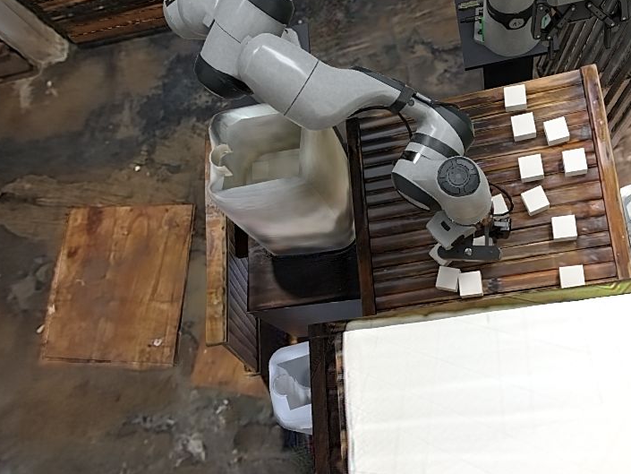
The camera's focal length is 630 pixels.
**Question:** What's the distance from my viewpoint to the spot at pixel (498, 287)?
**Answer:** 1.34 meters

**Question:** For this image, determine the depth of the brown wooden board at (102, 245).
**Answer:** 2.38 meters

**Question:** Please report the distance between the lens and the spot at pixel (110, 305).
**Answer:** 2.29 meters

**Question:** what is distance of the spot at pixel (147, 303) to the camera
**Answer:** 2.25 meters

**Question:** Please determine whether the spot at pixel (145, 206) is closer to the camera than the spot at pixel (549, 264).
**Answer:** No

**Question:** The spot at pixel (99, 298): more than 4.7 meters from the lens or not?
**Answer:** No

